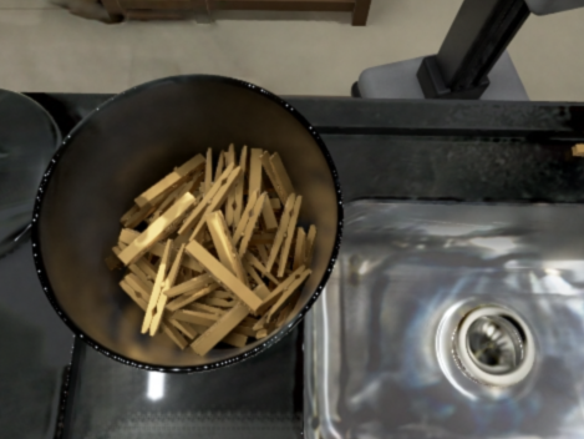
> If I drew a straight line from point (92,377) to point (385,410), how long would it be?
A: 37.6 cm
B: 22.7 cm
A
> Quick one: depth of point (115,69)?
A: 161.6 cm
B: 255.3 cm
A
> Depth-wise, which is further back, point (6,292) or point (557,414)?
A: point (6,292)
B: point (557,414)
B
> Give me the range from the camera to point (160,392).
A: 27.9 cm
B: 50.7 cm
C: 15.3 cm
D: 92.0 cm
B
> Depth of point (374,316) from the viewer?
A: 41.0 cm
B: 68.8 cm
B
